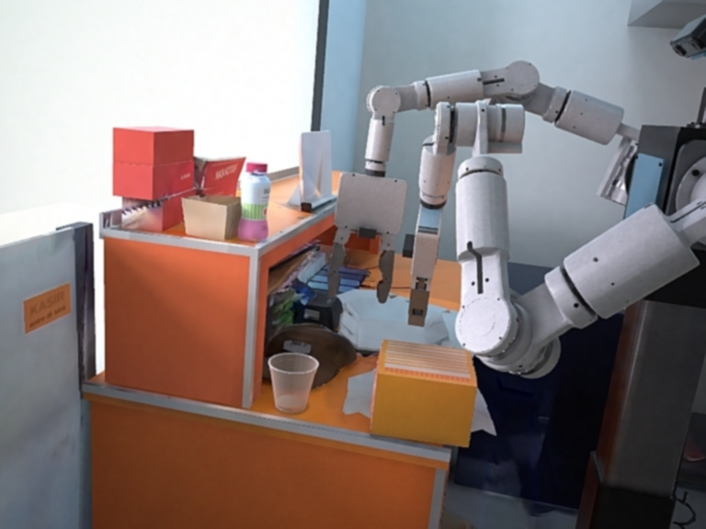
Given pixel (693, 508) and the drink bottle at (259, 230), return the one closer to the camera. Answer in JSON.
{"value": "drink bottle at (259, 230)"}
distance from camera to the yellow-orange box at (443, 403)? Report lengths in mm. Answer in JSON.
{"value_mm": 1089}
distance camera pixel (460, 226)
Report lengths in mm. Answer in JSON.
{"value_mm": 882}
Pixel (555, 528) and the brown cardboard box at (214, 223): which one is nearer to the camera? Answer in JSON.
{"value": "brown cardboard box at (214, 223)"}
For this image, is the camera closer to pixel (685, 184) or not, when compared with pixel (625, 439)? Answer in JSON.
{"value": true}
